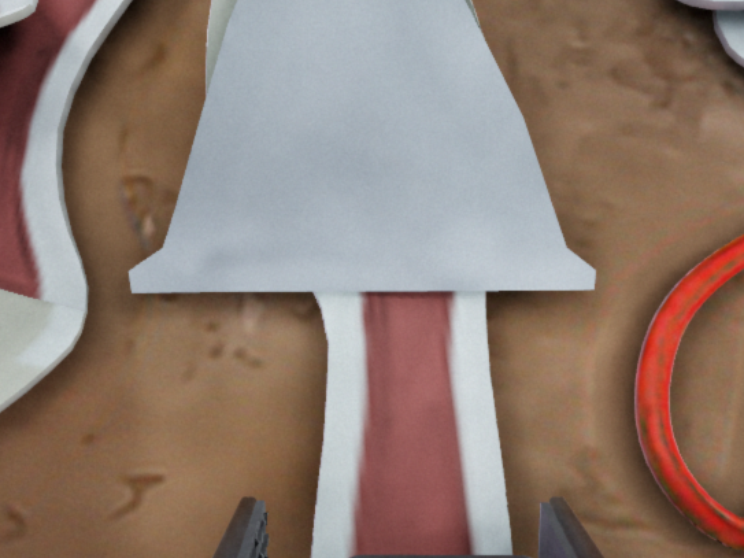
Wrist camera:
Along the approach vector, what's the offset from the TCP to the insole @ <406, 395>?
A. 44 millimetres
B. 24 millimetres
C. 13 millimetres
B
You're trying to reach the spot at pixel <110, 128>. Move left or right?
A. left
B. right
A
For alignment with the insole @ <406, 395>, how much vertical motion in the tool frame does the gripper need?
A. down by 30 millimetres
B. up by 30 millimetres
B
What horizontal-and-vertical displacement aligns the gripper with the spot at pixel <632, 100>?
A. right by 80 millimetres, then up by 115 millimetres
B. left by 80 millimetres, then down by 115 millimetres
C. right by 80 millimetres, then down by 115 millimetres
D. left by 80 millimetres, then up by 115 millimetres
A
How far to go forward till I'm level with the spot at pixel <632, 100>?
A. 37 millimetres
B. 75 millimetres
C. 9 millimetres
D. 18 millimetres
B
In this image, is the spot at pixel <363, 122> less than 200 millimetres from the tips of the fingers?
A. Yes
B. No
A
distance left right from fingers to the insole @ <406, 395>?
right by 2 millimetres
